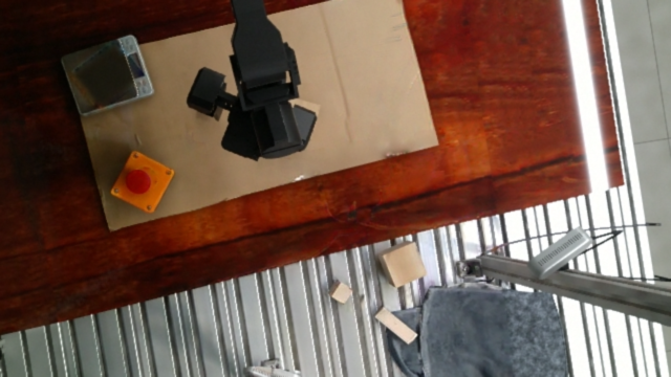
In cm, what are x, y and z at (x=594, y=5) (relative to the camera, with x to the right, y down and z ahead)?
(47.0, -33.1, 139.1)

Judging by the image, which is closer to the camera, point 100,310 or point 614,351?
point 100,310

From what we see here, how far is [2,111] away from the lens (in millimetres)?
1274

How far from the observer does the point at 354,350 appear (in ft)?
4.387

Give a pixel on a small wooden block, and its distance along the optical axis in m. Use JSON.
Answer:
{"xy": [338, 288], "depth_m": 1.304}

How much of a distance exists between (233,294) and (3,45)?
0.564 metres

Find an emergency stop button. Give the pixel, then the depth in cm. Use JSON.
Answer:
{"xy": [137, 181], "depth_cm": 119.1}

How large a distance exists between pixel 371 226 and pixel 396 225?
0.146 feet

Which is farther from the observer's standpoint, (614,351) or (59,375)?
(614,351)

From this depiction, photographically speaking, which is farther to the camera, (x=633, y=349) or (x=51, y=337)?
(x=633, y=349)

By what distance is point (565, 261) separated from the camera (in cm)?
99.8

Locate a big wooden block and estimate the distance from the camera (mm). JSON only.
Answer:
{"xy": [407, 269], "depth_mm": 1287}

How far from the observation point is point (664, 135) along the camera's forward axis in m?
2.197

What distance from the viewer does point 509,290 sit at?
4.436ft

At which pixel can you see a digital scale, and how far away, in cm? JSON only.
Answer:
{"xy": [88, 70], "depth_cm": 126.4}

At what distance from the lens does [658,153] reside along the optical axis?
7.201 ft

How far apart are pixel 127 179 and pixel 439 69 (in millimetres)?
568

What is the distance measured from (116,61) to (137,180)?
0.220 metres

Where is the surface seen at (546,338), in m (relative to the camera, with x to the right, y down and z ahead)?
(0.375, 0.267, 1.364)

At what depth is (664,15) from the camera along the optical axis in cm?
220.0

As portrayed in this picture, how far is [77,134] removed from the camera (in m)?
1.287
